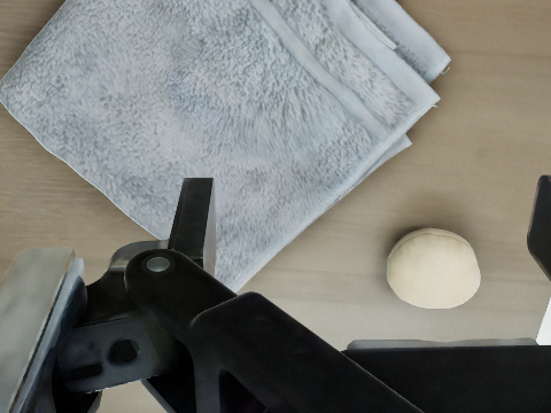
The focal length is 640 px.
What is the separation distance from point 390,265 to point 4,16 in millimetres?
252

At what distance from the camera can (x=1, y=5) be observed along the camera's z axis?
32.5 centimetres

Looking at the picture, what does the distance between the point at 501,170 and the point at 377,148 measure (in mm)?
81

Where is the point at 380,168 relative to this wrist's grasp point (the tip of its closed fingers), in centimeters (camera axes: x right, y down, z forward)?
(3.6, -1.8, 20.0)

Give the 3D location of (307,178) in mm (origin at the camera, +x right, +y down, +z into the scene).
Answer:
(17, -15, 349)

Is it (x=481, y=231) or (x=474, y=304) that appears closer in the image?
(x=481, y=231)

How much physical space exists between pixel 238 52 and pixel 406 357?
241 millimetres

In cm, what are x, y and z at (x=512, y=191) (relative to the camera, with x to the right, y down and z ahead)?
(14.0, -0.9, 38.0)

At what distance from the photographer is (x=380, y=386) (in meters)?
0.082

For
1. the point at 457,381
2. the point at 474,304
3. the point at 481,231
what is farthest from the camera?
the point at 474,304

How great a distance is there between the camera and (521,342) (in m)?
0.102

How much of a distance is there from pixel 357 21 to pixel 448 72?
6.3cm

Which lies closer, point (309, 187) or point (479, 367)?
point (479, 367)

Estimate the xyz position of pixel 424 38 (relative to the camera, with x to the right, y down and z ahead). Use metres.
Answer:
(0.077, -0.087, 0.334)

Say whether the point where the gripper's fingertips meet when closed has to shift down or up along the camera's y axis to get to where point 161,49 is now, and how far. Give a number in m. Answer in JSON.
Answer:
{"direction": "up", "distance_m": 0.073}

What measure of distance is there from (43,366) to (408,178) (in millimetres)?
306

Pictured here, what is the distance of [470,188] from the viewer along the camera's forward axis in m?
0.378

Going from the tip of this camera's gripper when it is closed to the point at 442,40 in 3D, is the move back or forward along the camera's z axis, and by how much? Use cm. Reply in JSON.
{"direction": "forward", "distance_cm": 16.5}

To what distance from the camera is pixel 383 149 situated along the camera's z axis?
349mm

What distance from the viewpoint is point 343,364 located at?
0.280ft

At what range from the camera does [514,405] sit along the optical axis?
0.288ft

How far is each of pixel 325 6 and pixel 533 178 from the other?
162 millimetres

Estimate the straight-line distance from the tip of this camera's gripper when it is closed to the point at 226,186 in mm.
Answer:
188

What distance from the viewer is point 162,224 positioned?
0.354 metres

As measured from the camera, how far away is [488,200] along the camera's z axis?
382mm

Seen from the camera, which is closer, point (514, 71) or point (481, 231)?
point (514, 71)

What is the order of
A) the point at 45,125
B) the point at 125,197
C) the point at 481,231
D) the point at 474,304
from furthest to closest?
1. the point at 474,304
2. the point at 481,231
3. the point at 125,197
4. the point at 45,125
